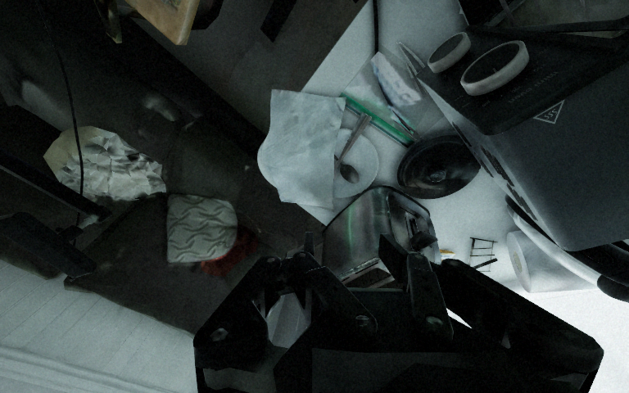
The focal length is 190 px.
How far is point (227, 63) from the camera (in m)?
1.007
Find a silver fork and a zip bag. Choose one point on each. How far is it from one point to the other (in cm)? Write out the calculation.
Silver fork: pixel (364, 117), depth: about 33.6 cm
Zip bag: pixel (408, 103), depth: about 31.7 cm
Gap in the image plane: about 6.9 cm
Depth gap = 33.6 - 31.7 = 1.9 cm
Distance = sqrt(gap in the image plane^2 + depth gap^2) = sqrt(6.9^2 + 1.9^2) = 7.2 cm
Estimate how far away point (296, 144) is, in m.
0.385
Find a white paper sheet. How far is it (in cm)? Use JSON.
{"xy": [301, 142], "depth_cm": 37.5}
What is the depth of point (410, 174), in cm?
38.9
